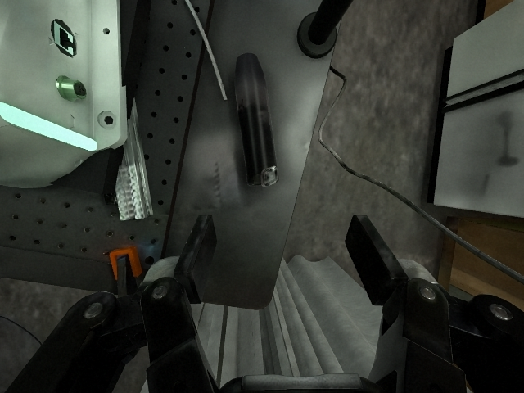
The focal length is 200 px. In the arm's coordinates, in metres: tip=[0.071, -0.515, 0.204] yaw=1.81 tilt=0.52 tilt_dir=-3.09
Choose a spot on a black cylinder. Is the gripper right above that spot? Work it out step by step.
Black cylinder: pixel (256, 160)
Going straight down, the gripper lands at: (257, 195)
Error right in the picture: about -0.004 m
Error up in the picture: about 0.044 m
Picture right, in the arm's axes = (cos(yaw), sin(yaw)) = (cos(1.81), sin(1.81)) = (-0.237, 0.972)
Picture up, in the arm's axes = (-sin(yaw), cos(yaw)) = (-0.972, -0.237)
Move = error right * picture right + error up * picture up = -0.004 * (-0.237, 0.972) + 0.044 * (-0.972, -0.237) = (-0.042, -0.014) m
Target = tip + move = (0.071, -0.515) + (-0.042, -0.014) = (0.029, -0.529) m
Distance to move = sqrt((-0.042)^2 + (-0.014)^2) = 0.044 m
Lined up (within 0.02 m)? 0.044 >= 0.02, so no
